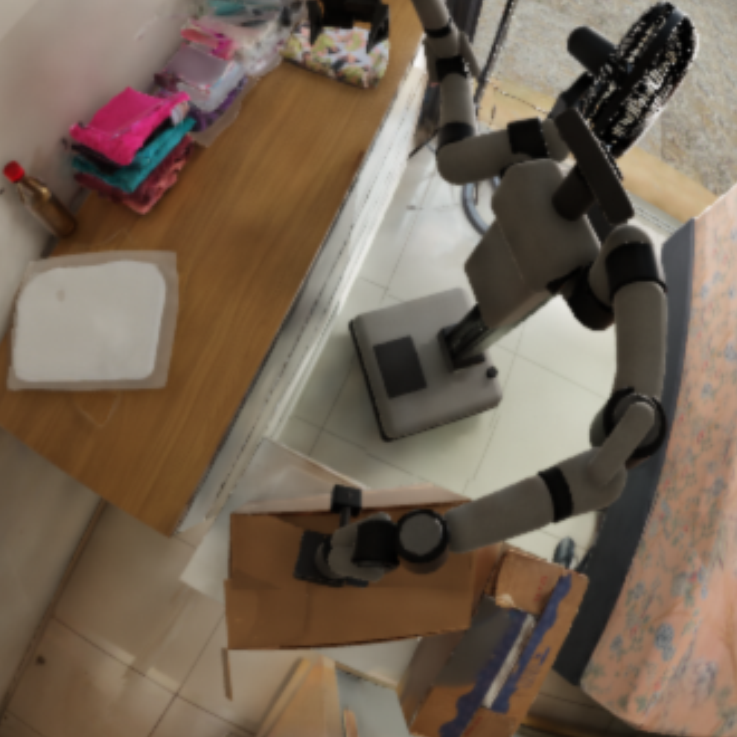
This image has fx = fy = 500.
the standing fan @ (584, 48) → the brown carton @ (461, 659) length: 159 centimetres
distance from camera to the standing fan @ (584, 48): 121 centimetres
farther of pixel (525, 293) and pixel (226, 675): Pixel (525, 293)
